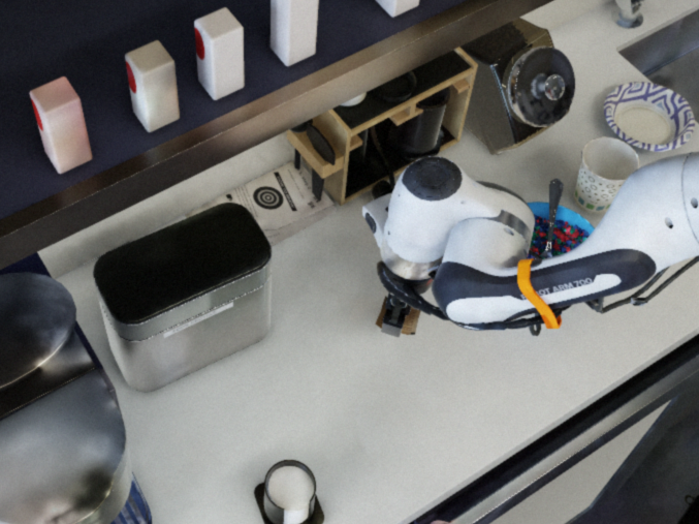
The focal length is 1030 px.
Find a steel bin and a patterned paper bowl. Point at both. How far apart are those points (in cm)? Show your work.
Steel bin: pixel (222, 275), depth ≈ 137.5 cm
Patterned paper bowl: pixel (648, 124), depth ≈ 178.8 cm
Gap across the image ≈ 76.9 cm
Depth gap = 178.8 − 137.5 = 41.3 cm
Total distance = √(gap across the image² + depth gap²) = √(76.9² + 41.3²) = 87.3 cm
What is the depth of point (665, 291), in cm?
159.1
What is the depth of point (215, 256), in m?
1.392
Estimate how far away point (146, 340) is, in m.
1.379
